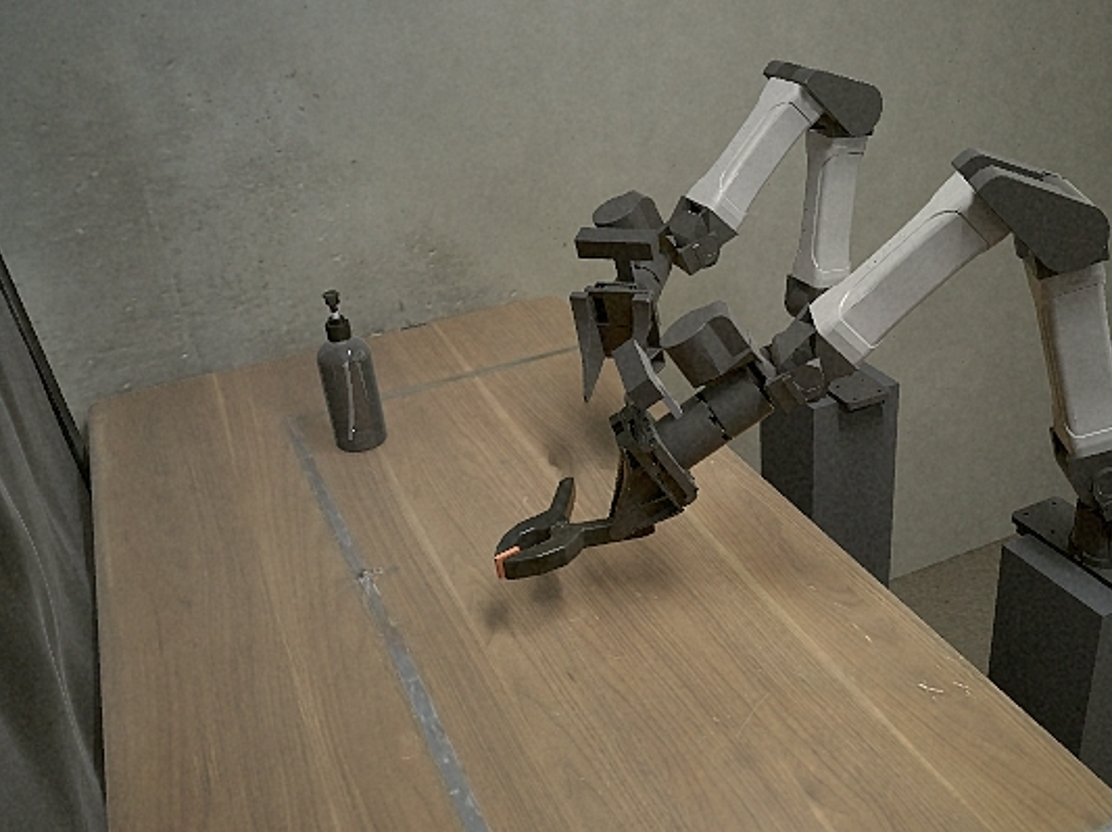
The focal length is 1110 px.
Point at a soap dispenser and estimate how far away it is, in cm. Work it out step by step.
Position in the image: (370, 430)
Endpoints: (341, 342), (363, 452)
Span in the image = √((363 - 341)² + (452 - 342)²) = 112 px
Actual span ≈ 14.9 cm
Distance from the camera = focal length · actual span / span in the image = 1110 · 14.9 / 112 = 147.7 cm
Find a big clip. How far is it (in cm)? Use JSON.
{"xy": [551, 530], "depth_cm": 109.5}
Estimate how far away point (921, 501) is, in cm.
247.0
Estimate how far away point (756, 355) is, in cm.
101.4
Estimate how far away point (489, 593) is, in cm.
115.7
